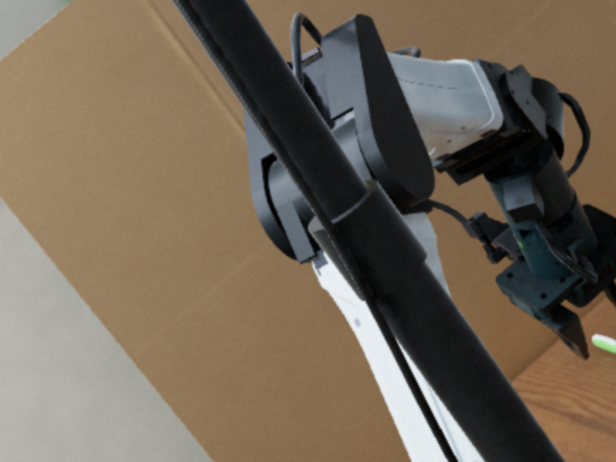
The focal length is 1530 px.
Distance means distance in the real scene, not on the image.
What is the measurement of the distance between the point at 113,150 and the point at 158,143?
0.041 m

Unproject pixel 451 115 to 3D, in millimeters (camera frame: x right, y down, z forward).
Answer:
(97, -78, 1032)

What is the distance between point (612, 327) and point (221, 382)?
1.226ft

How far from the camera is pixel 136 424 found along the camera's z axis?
138.0 cm

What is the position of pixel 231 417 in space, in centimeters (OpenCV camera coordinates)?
(-7.0, 16.9, 138.5)

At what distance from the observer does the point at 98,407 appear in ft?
4.485

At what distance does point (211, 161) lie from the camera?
1.367 m

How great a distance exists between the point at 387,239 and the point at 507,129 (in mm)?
572

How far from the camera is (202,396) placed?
4.512 feet

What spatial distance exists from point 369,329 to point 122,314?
0.504m

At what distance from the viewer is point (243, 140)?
1.376m

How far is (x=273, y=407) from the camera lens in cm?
139.7

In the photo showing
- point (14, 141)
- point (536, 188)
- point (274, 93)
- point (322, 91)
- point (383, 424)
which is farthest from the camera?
point (383, 424)

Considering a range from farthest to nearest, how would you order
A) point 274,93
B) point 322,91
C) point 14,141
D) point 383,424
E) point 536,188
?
point 383,424, point 14,141, point 536,188, point 322,91, point 274,93

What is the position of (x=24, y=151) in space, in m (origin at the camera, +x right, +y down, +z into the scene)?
(-0.241, -0.067, 1.314)

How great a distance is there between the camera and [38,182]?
1.319 m

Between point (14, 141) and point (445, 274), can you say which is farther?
point (445, 274)

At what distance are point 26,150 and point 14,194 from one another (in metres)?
0.038

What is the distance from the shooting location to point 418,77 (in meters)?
1.012

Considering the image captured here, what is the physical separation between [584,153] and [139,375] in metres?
0.447

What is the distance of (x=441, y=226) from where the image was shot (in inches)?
56.79

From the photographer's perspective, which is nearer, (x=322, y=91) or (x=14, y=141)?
(x=322, y=91)

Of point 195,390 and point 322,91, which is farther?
point 195,390
